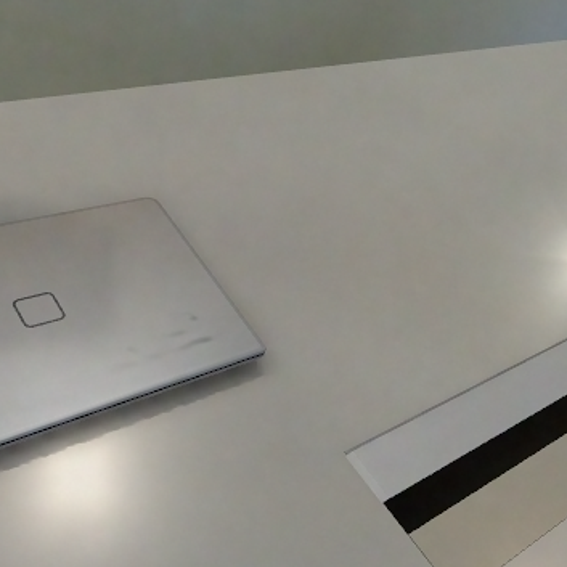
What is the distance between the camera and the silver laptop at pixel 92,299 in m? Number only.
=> 0.655
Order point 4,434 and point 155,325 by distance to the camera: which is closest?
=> point 4,434
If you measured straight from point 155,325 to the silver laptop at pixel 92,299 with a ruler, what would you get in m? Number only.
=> 0.058
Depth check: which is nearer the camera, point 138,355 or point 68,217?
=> point 138,355
